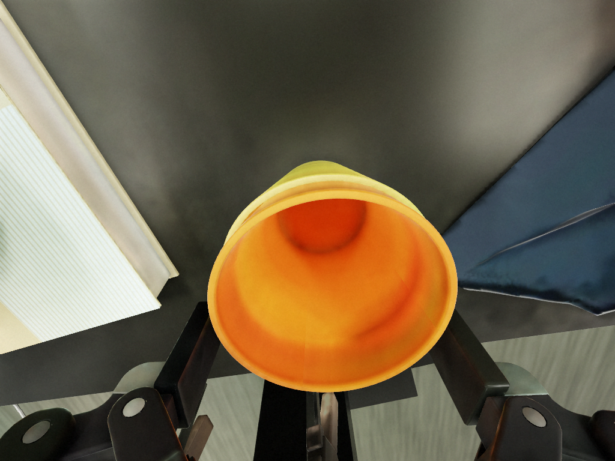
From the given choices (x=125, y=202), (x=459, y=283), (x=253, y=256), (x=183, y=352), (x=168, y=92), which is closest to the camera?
(x=183, y=352)

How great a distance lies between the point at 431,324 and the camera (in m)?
0.095

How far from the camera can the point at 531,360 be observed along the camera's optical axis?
4.177ft

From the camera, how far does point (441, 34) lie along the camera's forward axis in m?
0.142

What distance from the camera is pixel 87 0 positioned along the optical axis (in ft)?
0.446

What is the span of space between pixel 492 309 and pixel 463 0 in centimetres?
20.2

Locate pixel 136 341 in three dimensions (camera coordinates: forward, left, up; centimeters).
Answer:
(23.2, 14.2, -9.2)

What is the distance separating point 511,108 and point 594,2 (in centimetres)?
5.4

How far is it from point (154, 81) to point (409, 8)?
136 mm

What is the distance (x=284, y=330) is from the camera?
119 millimetres

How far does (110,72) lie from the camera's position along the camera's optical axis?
149 millimetres

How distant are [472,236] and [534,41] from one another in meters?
0.110

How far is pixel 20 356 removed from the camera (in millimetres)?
240

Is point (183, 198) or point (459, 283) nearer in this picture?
point (183, 198)

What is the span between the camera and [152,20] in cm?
13.9

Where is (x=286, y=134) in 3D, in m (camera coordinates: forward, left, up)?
(0.162, 0.012, 0.055)
